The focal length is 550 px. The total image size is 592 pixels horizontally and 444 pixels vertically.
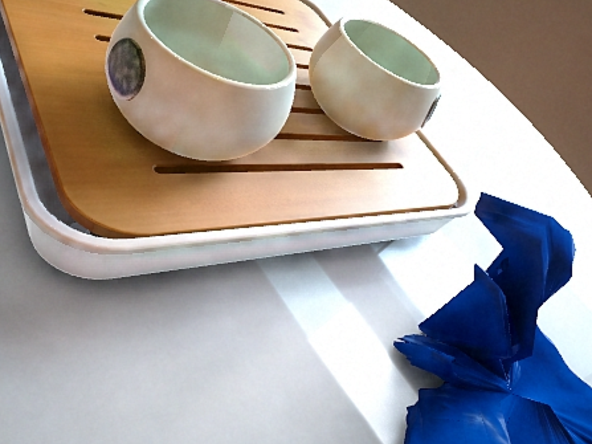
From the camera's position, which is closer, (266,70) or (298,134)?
(266,70)

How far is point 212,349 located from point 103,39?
0.452 feet

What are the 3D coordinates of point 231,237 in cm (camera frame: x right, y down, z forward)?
(-2.1, 0.5, 18.1)

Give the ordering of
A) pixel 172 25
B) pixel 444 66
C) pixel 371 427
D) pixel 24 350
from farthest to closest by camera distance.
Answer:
pixel 444 66, pixel 172 25, pixel 371 427, pixel 24 350

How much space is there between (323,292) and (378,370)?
3.6 cm

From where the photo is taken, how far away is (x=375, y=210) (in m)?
0.229

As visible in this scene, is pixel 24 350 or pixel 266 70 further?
pixel 266 70

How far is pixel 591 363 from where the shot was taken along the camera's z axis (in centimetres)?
26.4

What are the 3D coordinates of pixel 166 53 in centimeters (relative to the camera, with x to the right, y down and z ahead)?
(-3.9, -5.1, 16.5)

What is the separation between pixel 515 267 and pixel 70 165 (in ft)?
0.495

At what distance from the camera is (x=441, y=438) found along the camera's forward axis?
0.172 m

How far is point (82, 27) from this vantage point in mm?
227

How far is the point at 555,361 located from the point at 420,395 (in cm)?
6.6

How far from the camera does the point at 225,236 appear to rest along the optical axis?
7.08 inches

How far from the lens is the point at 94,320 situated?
0.170 meters

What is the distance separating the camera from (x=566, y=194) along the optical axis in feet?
1.295

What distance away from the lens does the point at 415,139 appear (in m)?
0.291
